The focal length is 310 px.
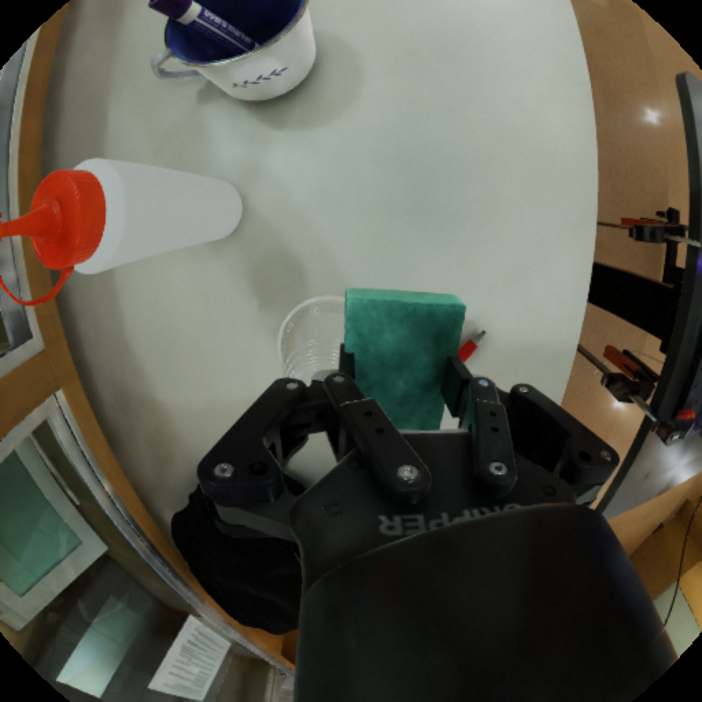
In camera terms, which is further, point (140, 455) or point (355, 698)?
point (140, 455)

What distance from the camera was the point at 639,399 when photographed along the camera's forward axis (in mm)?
251

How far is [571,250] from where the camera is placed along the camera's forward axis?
23.6 centimetres

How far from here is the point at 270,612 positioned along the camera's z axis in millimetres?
283

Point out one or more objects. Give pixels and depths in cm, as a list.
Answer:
- orange cap [69,214]: 7.4 cm
- purple marker [221,30]: 11.7 cm
- white bottle [135,229]: 10.3 cm

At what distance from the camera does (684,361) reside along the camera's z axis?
7.88 inches

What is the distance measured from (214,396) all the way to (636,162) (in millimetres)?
1694

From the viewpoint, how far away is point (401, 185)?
0.223m

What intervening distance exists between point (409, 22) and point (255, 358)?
1.145 ft

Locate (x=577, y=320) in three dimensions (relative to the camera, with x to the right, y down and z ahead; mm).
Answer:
(239, -33, 265)

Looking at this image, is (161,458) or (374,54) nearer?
(374,54)

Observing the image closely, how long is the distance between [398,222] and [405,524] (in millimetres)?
226

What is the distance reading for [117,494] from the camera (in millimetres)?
248

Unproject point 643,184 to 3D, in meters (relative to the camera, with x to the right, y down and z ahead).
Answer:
(1.295, -0.737, 0.783)

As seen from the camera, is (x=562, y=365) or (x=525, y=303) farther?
(x=562, y=365)

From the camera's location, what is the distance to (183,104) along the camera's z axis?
18.6 centimetres

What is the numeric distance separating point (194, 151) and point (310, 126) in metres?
0.104

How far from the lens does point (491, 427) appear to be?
0.294 ft
